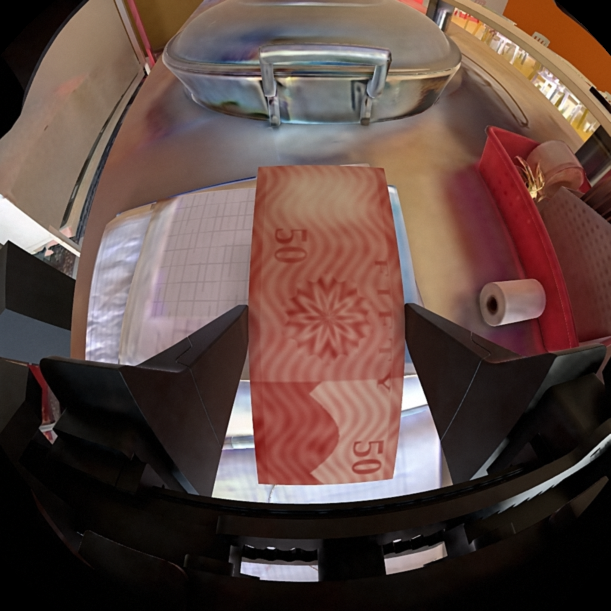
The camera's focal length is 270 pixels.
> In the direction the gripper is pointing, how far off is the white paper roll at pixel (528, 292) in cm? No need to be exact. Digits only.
6
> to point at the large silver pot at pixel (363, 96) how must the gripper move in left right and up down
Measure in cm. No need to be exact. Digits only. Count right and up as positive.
[+6, +15]
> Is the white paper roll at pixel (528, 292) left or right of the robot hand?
right
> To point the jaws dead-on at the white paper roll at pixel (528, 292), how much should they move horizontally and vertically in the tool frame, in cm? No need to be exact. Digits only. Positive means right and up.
[+18, -2]
